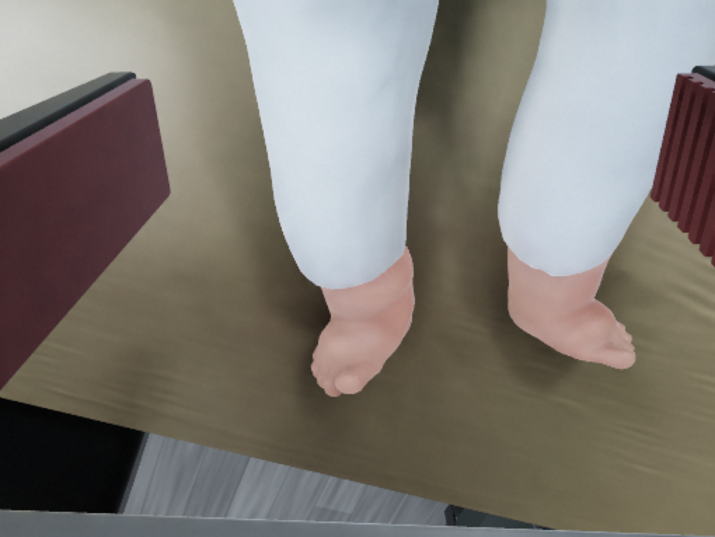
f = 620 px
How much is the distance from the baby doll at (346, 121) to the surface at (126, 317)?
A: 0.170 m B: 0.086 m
A: 0.170 m
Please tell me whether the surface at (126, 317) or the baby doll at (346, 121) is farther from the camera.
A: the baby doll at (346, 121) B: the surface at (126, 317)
B: the surface at (126, 317)
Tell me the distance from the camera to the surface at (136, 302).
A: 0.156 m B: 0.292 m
B: 0.292 m
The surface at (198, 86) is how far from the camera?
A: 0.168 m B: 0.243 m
B: 0.243 m
